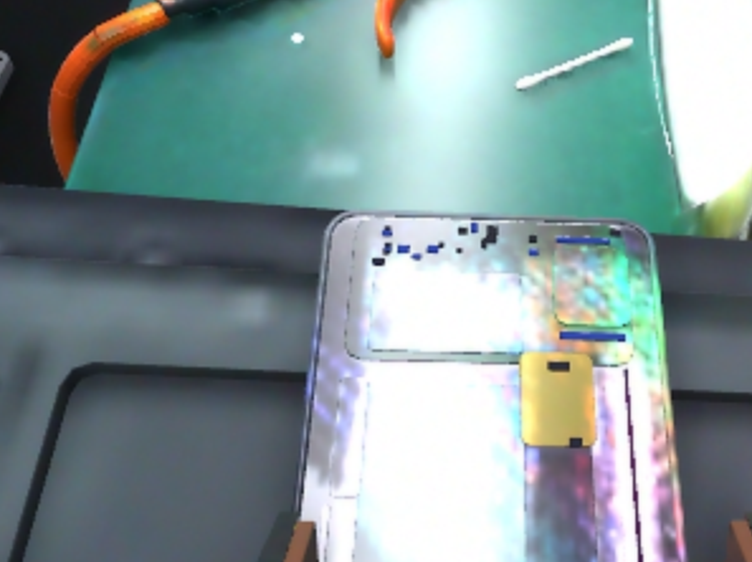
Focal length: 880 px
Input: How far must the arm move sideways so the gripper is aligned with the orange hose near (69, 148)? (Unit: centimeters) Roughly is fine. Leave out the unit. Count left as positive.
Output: 25
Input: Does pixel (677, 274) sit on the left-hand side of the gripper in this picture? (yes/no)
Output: No.
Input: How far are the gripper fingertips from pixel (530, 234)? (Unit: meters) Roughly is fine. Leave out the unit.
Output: 0.08
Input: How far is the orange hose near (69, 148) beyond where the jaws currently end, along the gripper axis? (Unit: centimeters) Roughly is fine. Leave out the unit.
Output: 35
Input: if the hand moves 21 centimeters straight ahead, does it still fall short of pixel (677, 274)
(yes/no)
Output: No.
